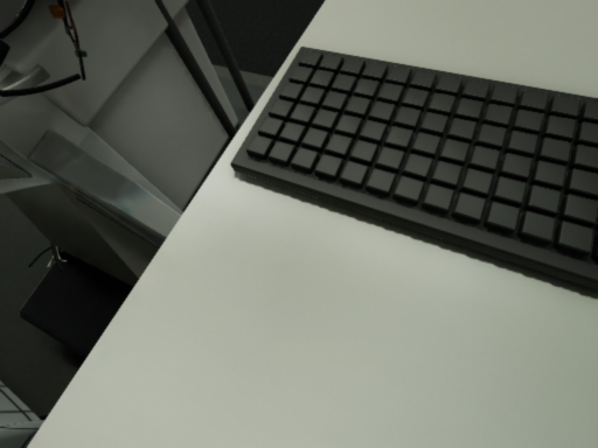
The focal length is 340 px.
(1) depth check: the keyboard located at (321, 114) vs the spot at pixel (270, 413), which is farther
Solution: the keyboard located at (321, 114)
(2) Between the keyboard located at (321, 114) and the spot at pixel (400, 335), what's the distance?
Solution: 16.5 centimetres
(3) How far does the camera sit from the spot at pixel (92, 317)?
Solution: 85.4 centimetres
(4) Would you say the spot at pixel (83, 11) or the spot at pixel (400, 335) is farther from the camera?
Solution: the spot at pixel (83, 11)
(5) What is the direct line distance between the spot at pixel (270, 413) and the spot at pixel (377, 253)?
Solution: 11.6 centimetres
(6) So how far away from us is the spot at pixel (474, 209) in this picture?
Solution: 20.6 centimetres
(7) Any idea how far the spot at pixel (474, 209) is from the spot at pixel (512, 224)?
Solution: 2.2 centimetres
(8) From where this photo was taken, how far away is the spot at pixel (377, 253)?
Solution: 22.3 centimetres
